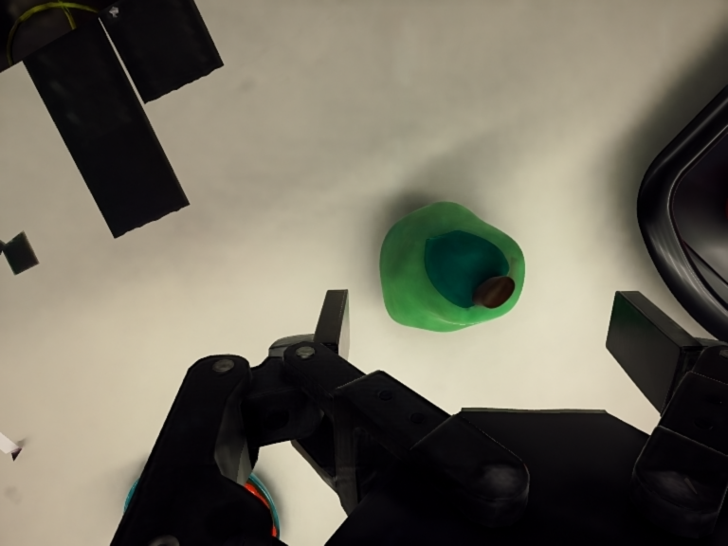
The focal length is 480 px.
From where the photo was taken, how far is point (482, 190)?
0.863ft

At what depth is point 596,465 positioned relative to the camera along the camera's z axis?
84mm

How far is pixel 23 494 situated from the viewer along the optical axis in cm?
31.6

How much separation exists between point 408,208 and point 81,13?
1.06 metres

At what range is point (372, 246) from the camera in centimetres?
27.2

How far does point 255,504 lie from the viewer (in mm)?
75

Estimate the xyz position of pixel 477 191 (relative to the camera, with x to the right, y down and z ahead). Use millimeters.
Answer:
(62, -45, 263)

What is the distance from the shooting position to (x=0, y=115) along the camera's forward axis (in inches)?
10.62

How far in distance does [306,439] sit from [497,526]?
0.191ft

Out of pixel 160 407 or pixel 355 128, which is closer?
pixel 355 128

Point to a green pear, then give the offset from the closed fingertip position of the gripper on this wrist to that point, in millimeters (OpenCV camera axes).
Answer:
(434, 259), offset (-9, -15, 28)

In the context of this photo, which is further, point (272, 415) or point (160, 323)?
point (160, 323)

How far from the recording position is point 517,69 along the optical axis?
250 mm

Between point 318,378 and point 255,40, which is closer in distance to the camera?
point 318,378

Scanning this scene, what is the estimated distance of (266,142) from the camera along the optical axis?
0.868 feet

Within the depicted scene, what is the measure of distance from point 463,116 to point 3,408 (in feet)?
1.09

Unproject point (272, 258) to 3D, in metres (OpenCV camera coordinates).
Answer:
(-0.052, -0.008, 0.277)

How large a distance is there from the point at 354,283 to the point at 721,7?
0.23m
